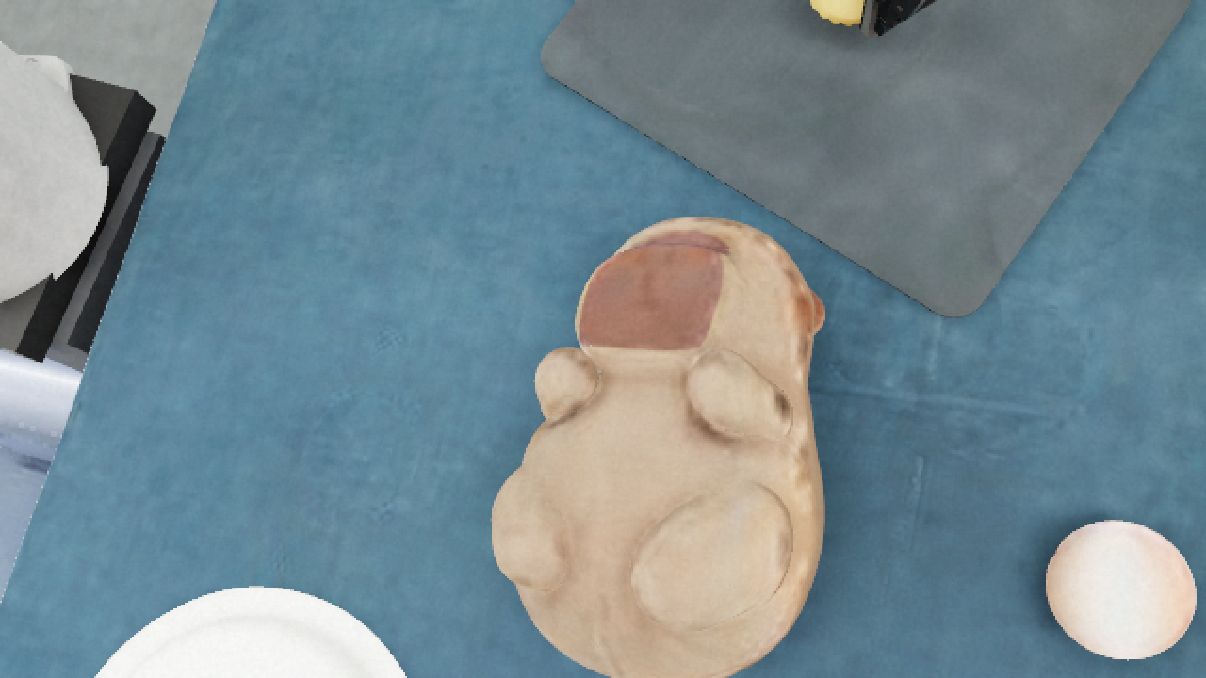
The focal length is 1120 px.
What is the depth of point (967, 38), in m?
0.63
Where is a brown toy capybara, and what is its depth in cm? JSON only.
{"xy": [711, 522], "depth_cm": 43.4}
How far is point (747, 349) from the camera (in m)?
0.49
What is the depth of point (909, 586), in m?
0.55
